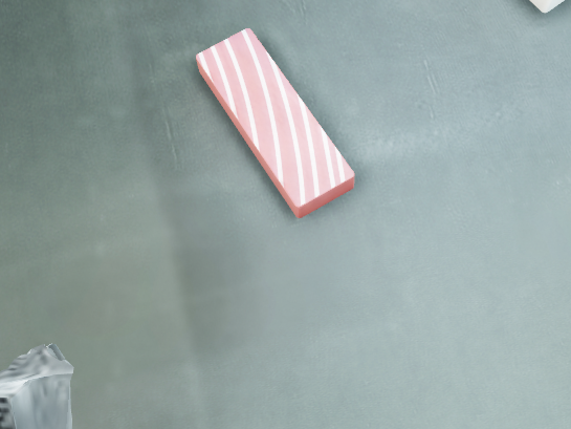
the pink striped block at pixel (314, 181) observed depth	284 mm
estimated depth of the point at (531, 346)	270 mm
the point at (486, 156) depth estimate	298 mm
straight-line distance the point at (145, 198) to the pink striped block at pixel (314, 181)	63 mm
